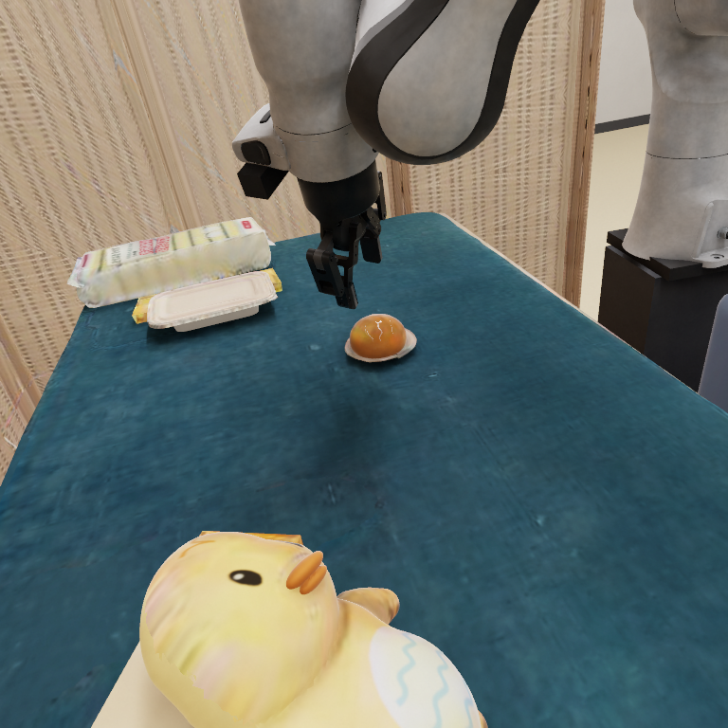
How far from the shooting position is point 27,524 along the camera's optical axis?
52.3cm

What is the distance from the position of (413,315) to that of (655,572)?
464 mm

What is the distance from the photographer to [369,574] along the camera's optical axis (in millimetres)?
428

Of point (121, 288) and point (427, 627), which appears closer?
point (427, 627)

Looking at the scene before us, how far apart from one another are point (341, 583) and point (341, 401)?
0.239 meters

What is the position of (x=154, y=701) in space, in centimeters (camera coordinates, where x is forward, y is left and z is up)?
(29.5, 11.1, -17.8)

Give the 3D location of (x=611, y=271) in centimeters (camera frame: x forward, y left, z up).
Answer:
(90.7, -40.1, 15.0)

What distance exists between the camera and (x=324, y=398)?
2.094ft

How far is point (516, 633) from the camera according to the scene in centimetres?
37.4

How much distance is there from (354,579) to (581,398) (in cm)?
30.6

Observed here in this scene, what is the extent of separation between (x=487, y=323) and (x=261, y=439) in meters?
0.337

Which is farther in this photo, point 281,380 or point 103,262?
point 103,262

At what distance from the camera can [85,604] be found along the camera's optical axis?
0.438 m

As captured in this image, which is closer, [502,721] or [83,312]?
[502,721]

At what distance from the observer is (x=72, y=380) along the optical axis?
749 millimetres

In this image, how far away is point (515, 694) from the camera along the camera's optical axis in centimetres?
34.2

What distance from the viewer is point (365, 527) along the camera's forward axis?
0.469 metres
